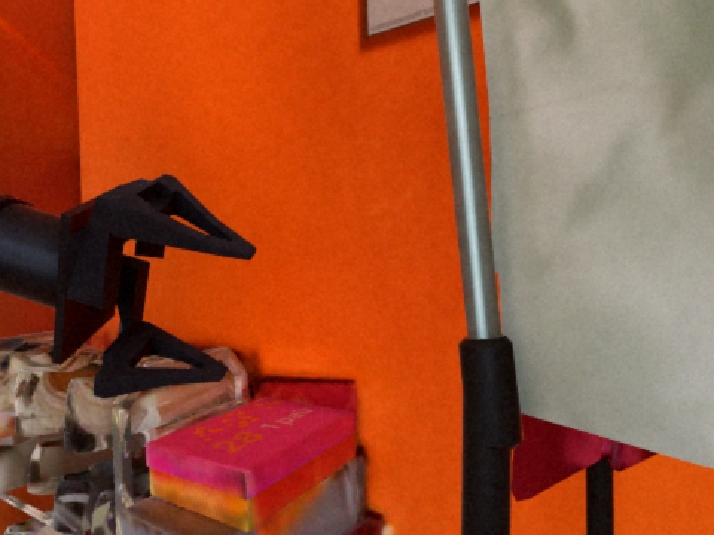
- the spot at pixel (97, 225) depth: 27.3 centimeters
- range to the pole near (491, 418): 23.4 centimeters
- the shoe rack near (125, 497) distance from lens: 61.6 centimeters
- the spot at pixel (558, 182) vs the pink shoe box near (278, 467) farther: The pink shoe box near (278, 467)
- the spot at pixel (259, 422) depth value: 69.7 centimeters
- range the pink shoe box near (278, 467) to the pole near (491, 418): 41.2 centimeters
- measured depth of the spot at pixel (603, 370): 20.3 centimeters
- the spot at pixel (597, 225) depth: 20.2 centimeters
